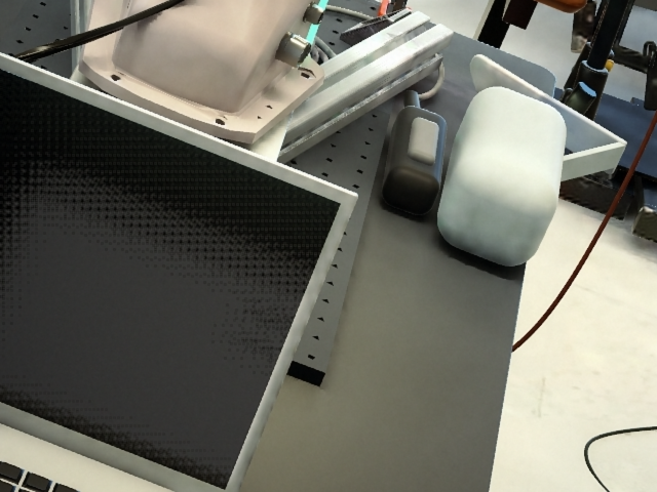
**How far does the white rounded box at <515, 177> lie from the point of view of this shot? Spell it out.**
Six feet.

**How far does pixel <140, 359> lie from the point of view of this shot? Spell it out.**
Five feet.

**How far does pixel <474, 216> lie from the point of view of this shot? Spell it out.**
Six feet.

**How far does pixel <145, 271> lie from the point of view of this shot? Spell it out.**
Five feet.

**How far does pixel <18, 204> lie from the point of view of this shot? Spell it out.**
Four feet.

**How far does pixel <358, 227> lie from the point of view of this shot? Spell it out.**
Six feet.

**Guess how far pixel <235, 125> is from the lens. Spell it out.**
Six feet.

